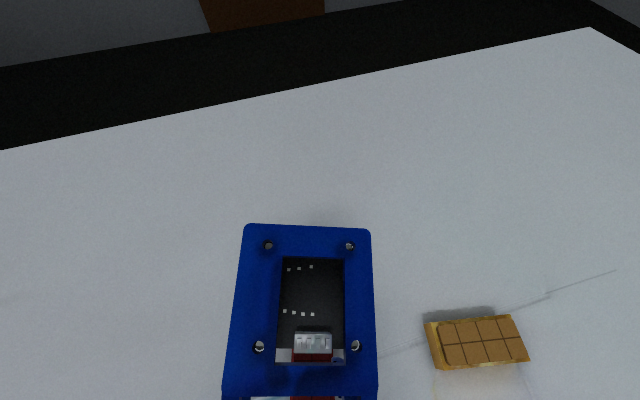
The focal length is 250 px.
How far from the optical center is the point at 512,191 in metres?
0.28

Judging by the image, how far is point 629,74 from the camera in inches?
14.33

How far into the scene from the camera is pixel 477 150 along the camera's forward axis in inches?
12.03

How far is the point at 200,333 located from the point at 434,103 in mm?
390

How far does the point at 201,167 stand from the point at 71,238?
0.15m

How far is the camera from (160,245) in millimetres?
261

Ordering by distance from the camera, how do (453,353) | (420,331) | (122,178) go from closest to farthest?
1. (453,353)
2. (420,331)
3. (122,178)

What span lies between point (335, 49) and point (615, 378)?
195.0cm

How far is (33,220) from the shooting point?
28.3 cm

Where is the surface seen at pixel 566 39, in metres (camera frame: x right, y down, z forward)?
(0.411, -0.268, 0.416)

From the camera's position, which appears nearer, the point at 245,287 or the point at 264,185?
the point at 245,287

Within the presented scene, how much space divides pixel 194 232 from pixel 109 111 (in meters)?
1.77

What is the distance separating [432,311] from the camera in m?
0.22

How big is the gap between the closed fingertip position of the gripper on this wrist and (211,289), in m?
0.13

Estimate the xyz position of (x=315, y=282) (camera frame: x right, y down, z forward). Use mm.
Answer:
(-2, 28, 85)

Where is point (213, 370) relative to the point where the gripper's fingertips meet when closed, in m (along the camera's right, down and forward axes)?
(-0.081, 0.040, 0.051)

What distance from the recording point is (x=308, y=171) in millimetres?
301

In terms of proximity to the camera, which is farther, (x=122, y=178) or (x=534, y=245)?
(x=122, y=178)

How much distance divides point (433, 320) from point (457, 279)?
0.04 meters

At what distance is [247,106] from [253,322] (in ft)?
1.15

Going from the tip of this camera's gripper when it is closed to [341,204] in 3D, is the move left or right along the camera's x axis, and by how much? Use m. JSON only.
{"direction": "right", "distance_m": 0.029}

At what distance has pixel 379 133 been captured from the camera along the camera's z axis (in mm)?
327

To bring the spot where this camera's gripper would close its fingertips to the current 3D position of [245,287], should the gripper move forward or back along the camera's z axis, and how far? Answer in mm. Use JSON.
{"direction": "back", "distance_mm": 76}

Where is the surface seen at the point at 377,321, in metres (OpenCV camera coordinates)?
(0.050, 0.105, 0.216)

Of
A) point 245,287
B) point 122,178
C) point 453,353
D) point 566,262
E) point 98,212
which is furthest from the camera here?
point 122,178

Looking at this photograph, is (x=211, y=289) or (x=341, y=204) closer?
(x=211, y=289)

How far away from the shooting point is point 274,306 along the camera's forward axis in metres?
0.07
